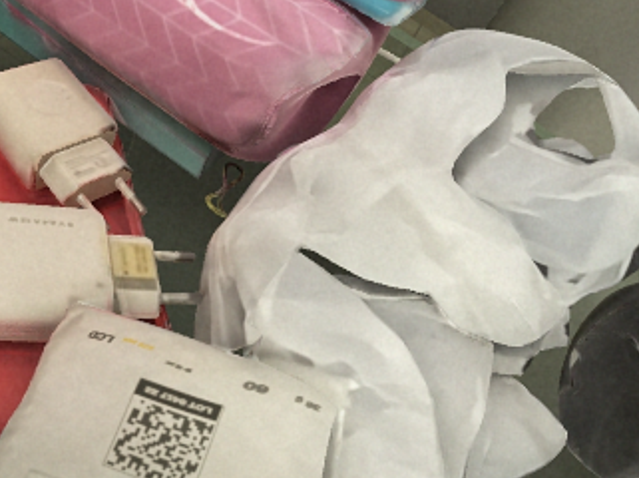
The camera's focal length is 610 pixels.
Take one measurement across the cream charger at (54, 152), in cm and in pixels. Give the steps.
Real size: about 4.7 cm
Opposite edges: (18, 179), (109, 114)
Apparent size = sqrt((109 - 18)^2 + (179 - 114)^2) = 112 px
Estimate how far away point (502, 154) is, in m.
0.269
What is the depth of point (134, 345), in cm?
17.1
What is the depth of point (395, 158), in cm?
23.0
